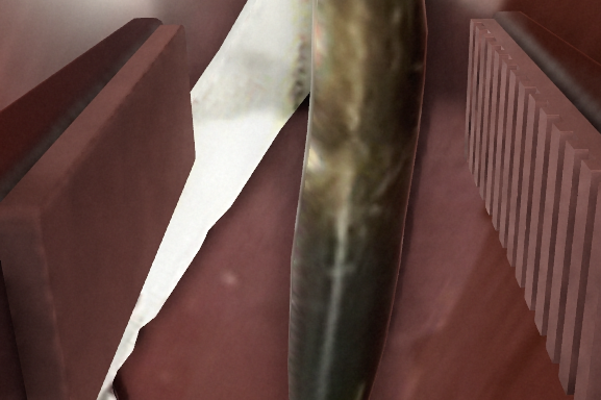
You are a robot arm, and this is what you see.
camera image wise should i go up or down to be aiming at the spot at pixel column 308, row 383
=> Down
Report fingertip-to-spot at pixel column 206, row 123 range. In inches, please.
=> Around 1.0 inches
Looking down the gripper's axis, how far ahead of the tips is the spot at pixel column 308, row 383 (inches)?
=> Around 0.2 inches
